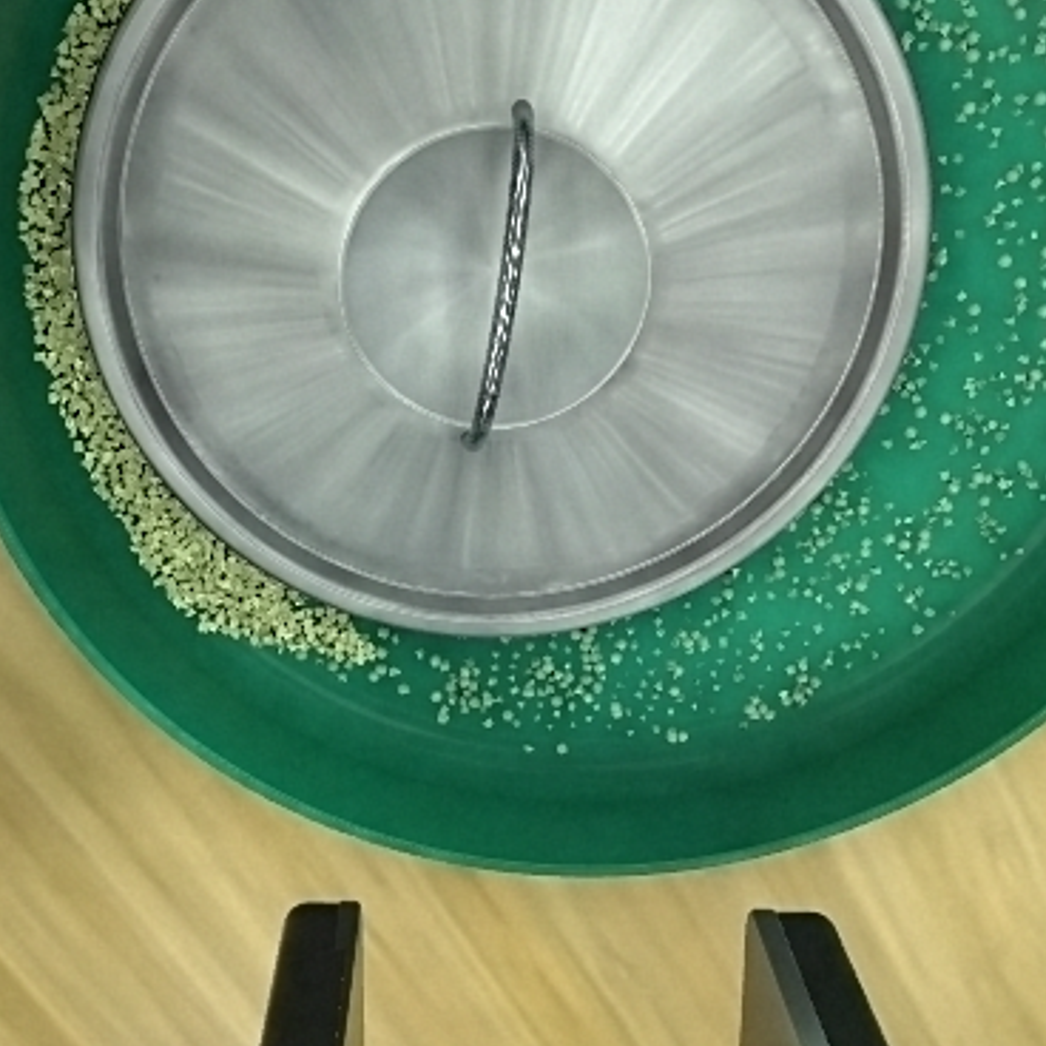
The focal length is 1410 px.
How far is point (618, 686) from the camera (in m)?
0.24
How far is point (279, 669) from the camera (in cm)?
23.7
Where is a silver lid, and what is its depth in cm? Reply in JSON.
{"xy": [621, 220], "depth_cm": 19.5}
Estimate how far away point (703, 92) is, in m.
0.19
